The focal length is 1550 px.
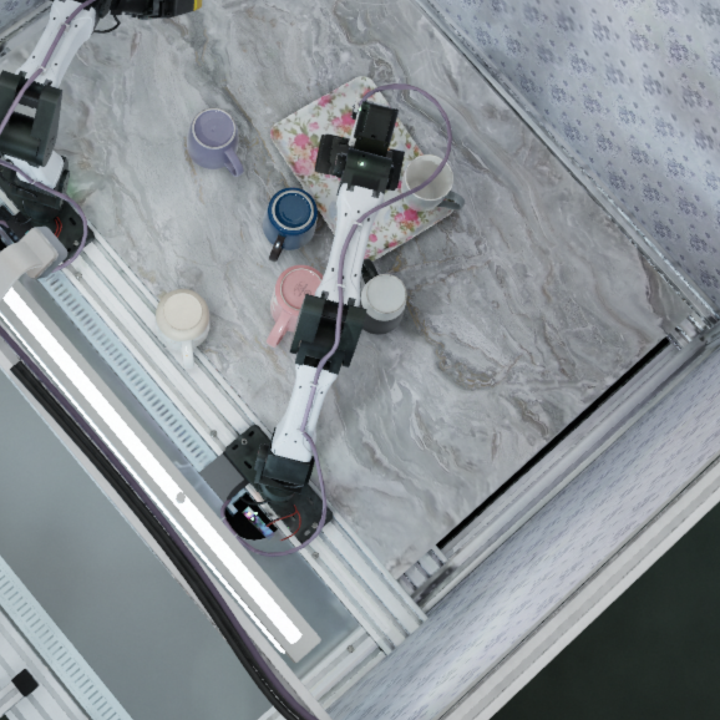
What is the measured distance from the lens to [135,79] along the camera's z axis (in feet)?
8.688

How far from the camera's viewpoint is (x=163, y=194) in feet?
8.569

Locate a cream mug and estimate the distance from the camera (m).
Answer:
[176,323], 2.473 m

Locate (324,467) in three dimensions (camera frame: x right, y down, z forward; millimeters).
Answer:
(-58, 175, 2551)

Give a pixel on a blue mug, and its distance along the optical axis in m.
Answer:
(287, 218), 2.545 m

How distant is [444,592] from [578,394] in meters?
0.400

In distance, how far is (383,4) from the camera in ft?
8.976

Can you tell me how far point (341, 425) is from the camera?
2569 mm

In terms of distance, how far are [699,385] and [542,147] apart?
0.540 metres

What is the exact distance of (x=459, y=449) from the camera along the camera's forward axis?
101.82 inches

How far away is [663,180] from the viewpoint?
8.387ft

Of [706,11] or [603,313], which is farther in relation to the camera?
[603,313]

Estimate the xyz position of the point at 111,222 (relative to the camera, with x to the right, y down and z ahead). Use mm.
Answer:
(-418, -231, 2590)

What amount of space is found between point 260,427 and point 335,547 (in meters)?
0.228

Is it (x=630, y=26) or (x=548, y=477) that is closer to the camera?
(x=630, y=26)

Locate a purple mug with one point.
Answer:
(217,137)

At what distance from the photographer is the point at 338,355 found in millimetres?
2232

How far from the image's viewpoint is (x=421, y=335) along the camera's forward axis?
103.08 inches

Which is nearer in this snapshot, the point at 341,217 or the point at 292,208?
the point at 341,217

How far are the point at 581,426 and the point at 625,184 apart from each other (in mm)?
422
